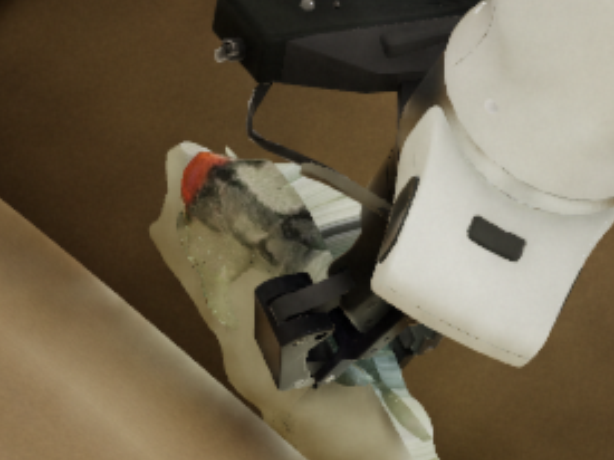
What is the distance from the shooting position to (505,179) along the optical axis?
0.733 meters

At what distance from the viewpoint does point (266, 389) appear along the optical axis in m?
0.924

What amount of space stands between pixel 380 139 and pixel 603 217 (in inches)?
13.10

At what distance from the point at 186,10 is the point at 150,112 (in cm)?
5.8

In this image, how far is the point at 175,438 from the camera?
2.406 ft

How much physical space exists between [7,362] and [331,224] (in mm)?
284

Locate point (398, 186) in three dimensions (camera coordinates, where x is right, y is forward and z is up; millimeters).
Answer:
(33, 762, 16)

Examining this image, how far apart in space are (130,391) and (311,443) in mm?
174

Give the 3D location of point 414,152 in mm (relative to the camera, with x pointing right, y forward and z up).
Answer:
(38, 754, 27)

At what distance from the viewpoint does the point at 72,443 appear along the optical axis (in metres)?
0.653

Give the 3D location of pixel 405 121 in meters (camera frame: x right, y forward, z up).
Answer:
(0.036, 0.776, 0.040)

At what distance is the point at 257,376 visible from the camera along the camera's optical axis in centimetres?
92.9

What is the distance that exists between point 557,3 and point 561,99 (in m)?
0.035

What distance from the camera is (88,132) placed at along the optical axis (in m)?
1.076

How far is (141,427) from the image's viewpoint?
71.8cm

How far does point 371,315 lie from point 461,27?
0.147m

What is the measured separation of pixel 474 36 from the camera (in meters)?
0.731

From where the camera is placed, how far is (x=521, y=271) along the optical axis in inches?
28.85
